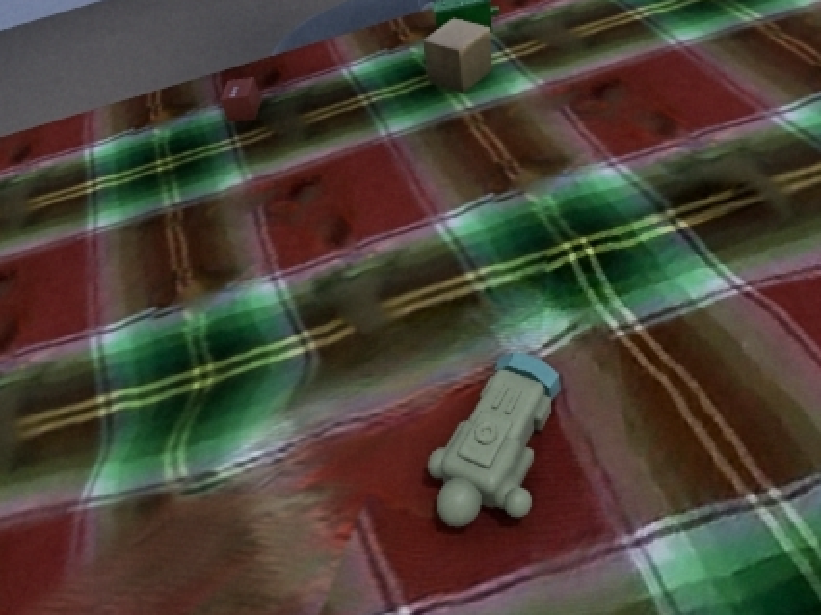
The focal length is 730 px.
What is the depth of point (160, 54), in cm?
169.1
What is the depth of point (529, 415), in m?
0.23
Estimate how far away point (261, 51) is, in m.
1.60
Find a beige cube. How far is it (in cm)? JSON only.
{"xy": [465, 43], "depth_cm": 37.6}
